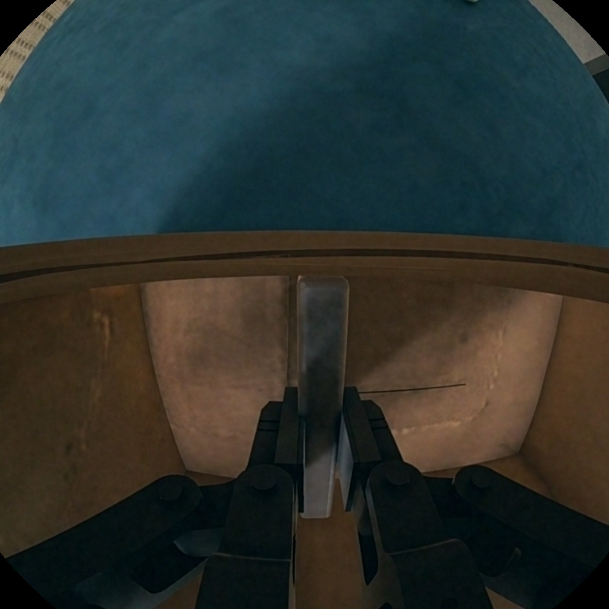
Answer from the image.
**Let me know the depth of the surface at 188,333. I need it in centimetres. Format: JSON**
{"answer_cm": 10.7}

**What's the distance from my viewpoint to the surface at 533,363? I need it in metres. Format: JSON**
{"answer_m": 0.115}

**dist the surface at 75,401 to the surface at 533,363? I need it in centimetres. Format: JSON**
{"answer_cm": 21.4}

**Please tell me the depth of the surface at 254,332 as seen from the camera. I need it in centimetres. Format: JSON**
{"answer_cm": 10.7}

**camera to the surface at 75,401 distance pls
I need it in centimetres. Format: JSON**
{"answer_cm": 6.1}

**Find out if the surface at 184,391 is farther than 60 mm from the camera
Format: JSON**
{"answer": true}

